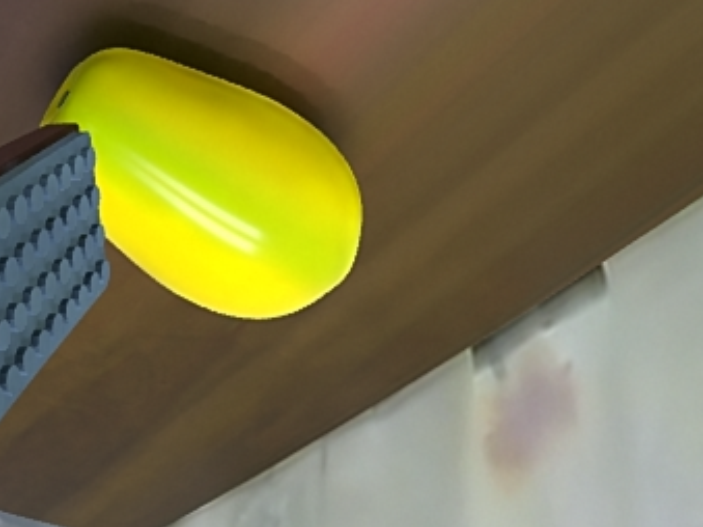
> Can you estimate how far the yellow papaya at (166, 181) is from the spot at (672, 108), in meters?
0.193
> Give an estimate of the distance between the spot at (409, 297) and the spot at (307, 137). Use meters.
0.143
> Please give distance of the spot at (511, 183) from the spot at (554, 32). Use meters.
0.073
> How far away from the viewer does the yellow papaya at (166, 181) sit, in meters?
0.212
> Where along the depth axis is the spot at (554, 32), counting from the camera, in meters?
0.255
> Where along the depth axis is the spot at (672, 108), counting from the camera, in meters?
0.289
